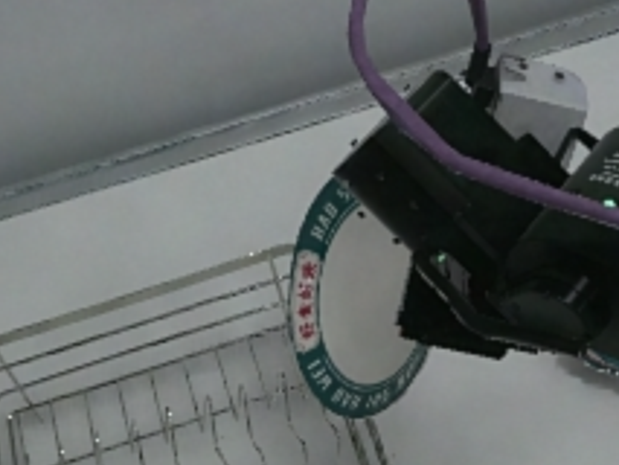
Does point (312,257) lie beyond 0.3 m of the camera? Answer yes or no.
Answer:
Yes
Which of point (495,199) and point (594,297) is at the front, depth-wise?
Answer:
Point (594,297)
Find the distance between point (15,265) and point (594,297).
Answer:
Approx. 0.743 m
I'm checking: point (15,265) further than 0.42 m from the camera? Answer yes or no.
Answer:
Yes
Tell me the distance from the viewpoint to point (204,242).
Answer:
Approx. 0.976 m
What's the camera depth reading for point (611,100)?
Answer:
Approx. 1.010 m
